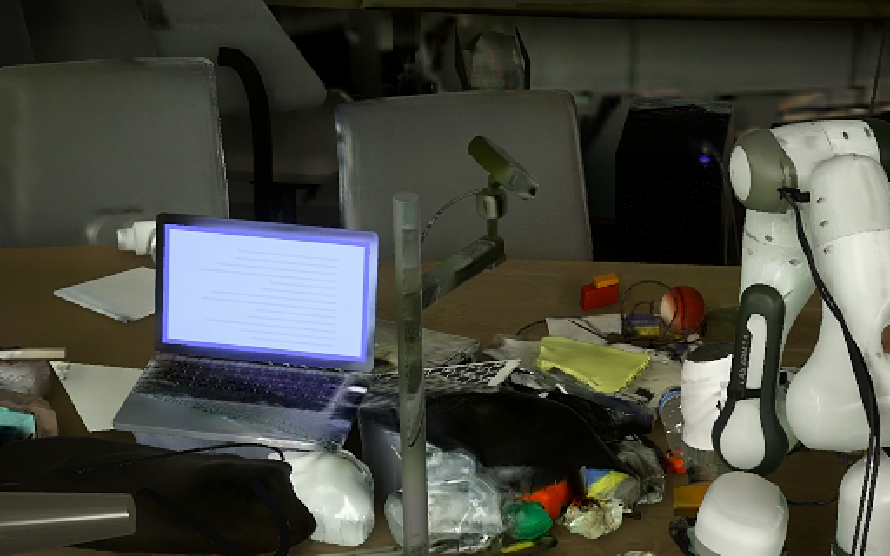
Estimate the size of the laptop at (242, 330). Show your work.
Physical size ≈ 34.5 cm
Opposite edges: (155, 321), (375, 344)
Apparent size = √((375 - 155)² + (344 - 321)²) = 221 px
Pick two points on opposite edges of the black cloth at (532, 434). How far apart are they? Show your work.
Physical size ≈ 14.2 cm
Opposite edges: (518, 491), (542, 398)
Apparent size = √((542 - 518)² + (491 - 398)²) = 96 px
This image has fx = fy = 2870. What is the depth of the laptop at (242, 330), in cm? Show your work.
Depth = focal length × physical size / apparent size = 2870 × 34.5 / 221 = 448.0 cm
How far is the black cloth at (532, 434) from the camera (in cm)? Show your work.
Depth = focal length × physical size / apparent size = 2870 × 14.2 / 96 = 424.5 cm
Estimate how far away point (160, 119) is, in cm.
513.8
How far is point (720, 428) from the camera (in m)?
3.710
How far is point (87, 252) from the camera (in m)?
5.108
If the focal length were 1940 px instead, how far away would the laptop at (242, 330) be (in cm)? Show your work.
Depth = focal length × physical size / apparent size = 1940 × 34.5 / 221 = 302.9 cm
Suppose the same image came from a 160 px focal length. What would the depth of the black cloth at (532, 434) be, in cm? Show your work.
Depth = focal length × physical size / apparent size = 160 × 14.2 / 96 = 23.7 cm
